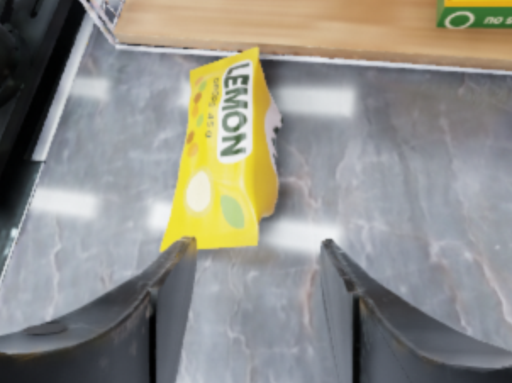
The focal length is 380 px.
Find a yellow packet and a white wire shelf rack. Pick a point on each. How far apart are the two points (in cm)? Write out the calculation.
Yellow packet: pixel (228, 112), depth ≈ 20.4 cm
White wire shelf rack: pixel (360, 16), depth ≈ 23.0 cm
Difference in the image plane ≈ 10.1 cm
Depth difference = 23.0 − 20.4 = 2.6 cm
Straight-line distance = √(difference in the image plane² + depth difference²) = √(10.1² + 2.6²) = 10.4 cm
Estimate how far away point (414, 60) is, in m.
0.222
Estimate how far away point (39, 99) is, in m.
0.268
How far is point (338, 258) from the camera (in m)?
0.122
